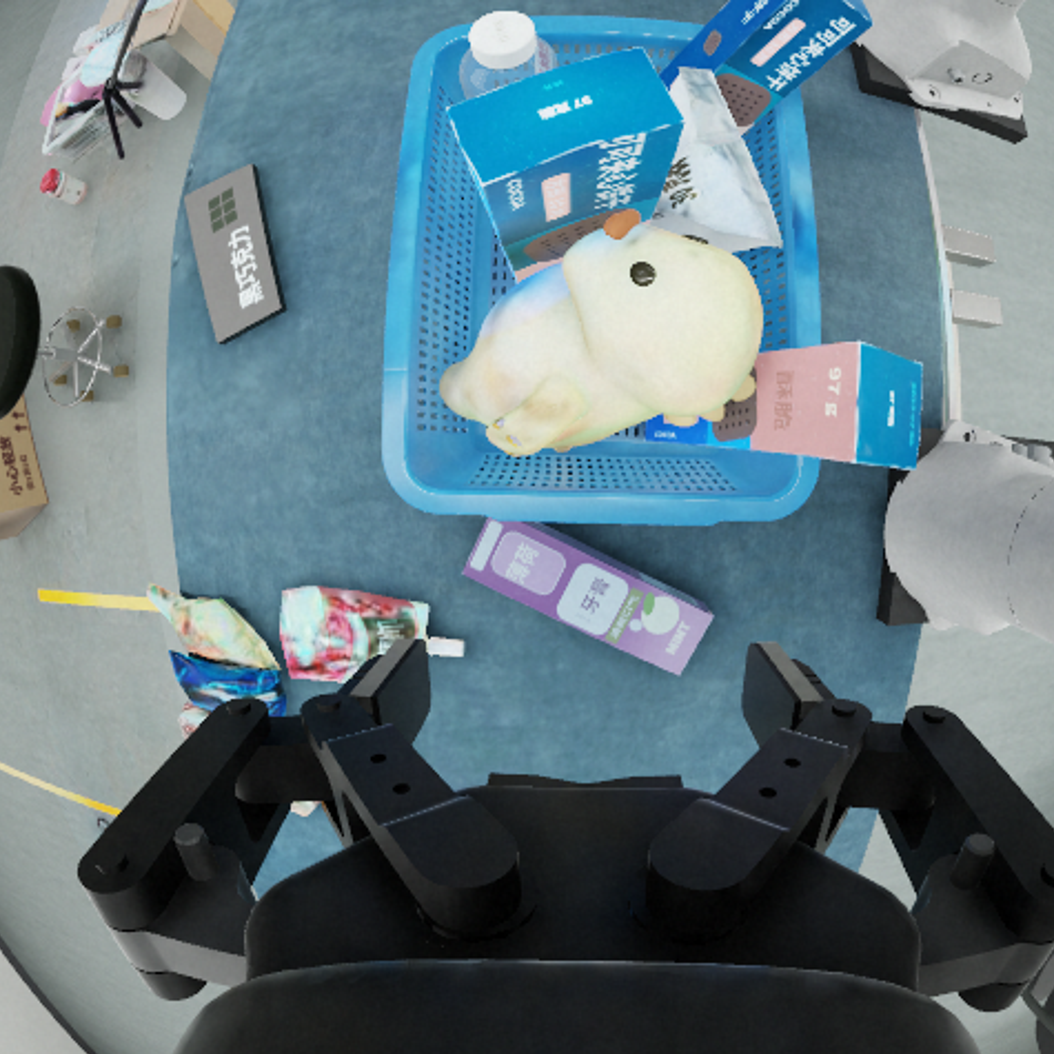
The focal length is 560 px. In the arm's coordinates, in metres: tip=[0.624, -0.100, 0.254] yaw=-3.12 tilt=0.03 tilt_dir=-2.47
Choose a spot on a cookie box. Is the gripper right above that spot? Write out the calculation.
Cookie box: at (853, 402)
Going straight down, the gripper lands at: (578, 518)
Gap right in the image: about 0.116 m
Gap up in the image: about 0.080 m
Image right, in the arm's axes = (cos(yaw), sin(yaw)) = (cos(-3.12), sin(-3.12)) = (-1.000, -0.022)
Image up, in the arm's axes = (-sin(yaw), cos(yaw)) = (0.022, -1.000)
Move = gap right * image right + gap up * image up = 0.116 * (-1.000, -0.022) + 0.080 * (0.022, -1.000) = (-0.114, -0.083) m
Goal = tip + move = (0.624, -0.100) + (-0.114, -0.083) = (0.510, -0.183) m
Length of the move = sqrt((-0.114)^2 + (-0.083)^2) = 0.141 m
Lined up (within 0.02 m)? 0.141 >= 0.02, so no
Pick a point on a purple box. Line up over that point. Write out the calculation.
Purple box: at (629, 613)
Going straight down, the gripper lands at: (578, 518)
Gap right in the image: about 0.038 m
Gap up in the image: about -0.067 m
Image right, in the arm's axes = (cos(yaw), sin(yaw)) = (cos(-3.12), sin(-3.12)) = (-1.000, -0.022)
Image up, in the arm's axes = (-sin(yaw), cos(yaw)) = (0.022, -1.000)
Move = gap right * image right + gap up * image up = 0.038 * (-1.000, -0.022) + (-0.067) * (0.022, -1.000) = (-0.039, 0.066) m
Goal = tip + move = (0.624, -0.100) + (-0.039, 0.066) = (0.585, -0.034) m
Length of the move = sqrt((-0.039)^2 + 0.066^2) = 0.077 m
Lined up before moving (within 0.02 m)? 0.077 >= 0.02, so no
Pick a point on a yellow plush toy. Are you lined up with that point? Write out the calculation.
Yellow plush toy: at (693, 349)
Going straight down, the gripper lands at: (578, 518)
Gap right in the image: about 0.050 m
Gap up in the image: about 0.103 m
Image right, in the arm's axes = (cos(yaw), sin(yaw)) = (cos(-3.12), sin(-3.12)) = (-1.000, -0.022)
Image up, in the arm's axes = (-sin(yaw), cos(yaw)) = (0.022, -1.000)
Move = gap right * image right + gap up * image up = 0.050 * (-1.000, -0.022) + 0.103 * (0.022, -1.000) = (-0.048, -0.104) m
Goal = tip + move = (0.624, -0.100) + (-0.048, -0.104) = (0.576, -0.204) m
Length of the move = sqrt((-0.048)^2 + (-0.104)^2) = 0.115 m
Lined up (within 0.02 m)? 0.115 >= 0.02, so no
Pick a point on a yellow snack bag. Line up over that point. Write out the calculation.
Yellow snack bag: at (194, 624)
Going straight down, the gripper lands at: (578, 518)
Gap right in the image: about -0.342 m
Gap up in the image: about -0.090 m
Image right, in the arm's axes = (cos(yaw), sin(yaw)) = (cos(-3.12), sin(-3.12)) = (-1.000, -0.022)
Image up, in the arm's axes = (-sin(yaw), cos(yaw)) = (0.022, -1.000)
Move = gap right * image right + gap up * image up = -0.342 * (-1.000, -0.022) + (-0.090) * (0.022, -1.000) = (0.340, 0.098) m
Goal = tip + move = (0.624, -0.100) + (0.340, 0.098) = (0.964, -0.002) m
Length of the move = sqrt(0.340^2 + 0.098^2) = 0.354 m
Lined up before moving (within 0.02 m)? 0.354 >= 0.02, so no
